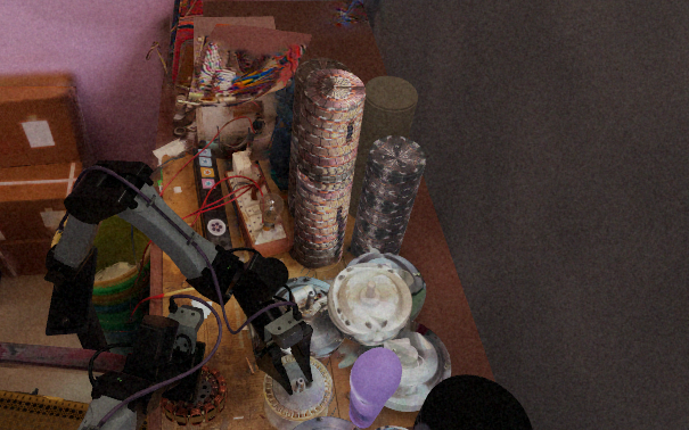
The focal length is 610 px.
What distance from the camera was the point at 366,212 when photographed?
130.6 centimetres

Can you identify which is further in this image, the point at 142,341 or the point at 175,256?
the point at 175,256

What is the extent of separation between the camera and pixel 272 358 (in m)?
1.022

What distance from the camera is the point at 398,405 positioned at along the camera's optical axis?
1169 millimetres

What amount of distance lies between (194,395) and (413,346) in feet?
1.437

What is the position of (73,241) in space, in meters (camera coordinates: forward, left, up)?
(1.089, 0.495, -0.049)

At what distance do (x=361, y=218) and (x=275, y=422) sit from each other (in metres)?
0.455

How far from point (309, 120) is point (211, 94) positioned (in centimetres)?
53.3

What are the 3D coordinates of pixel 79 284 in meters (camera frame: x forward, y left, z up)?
(1.236, 0.549, -0.145)

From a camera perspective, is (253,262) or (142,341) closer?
(142,341)

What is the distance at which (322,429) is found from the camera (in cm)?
109.6

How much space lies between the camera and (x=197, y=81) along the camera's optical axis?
1545mm

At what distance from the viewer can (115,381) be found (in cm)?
85.3

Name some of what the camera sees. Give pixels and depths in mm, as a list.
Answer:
- round motor housing [352,298]: 1210 mm

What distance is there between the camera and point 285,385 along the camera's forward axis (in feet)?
3.541

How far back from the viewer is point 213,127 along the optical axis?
64.01 inches

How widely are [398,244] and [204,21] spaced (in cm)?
89.6

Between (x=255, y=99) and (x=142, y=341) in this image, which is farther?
(x=255, y=99)
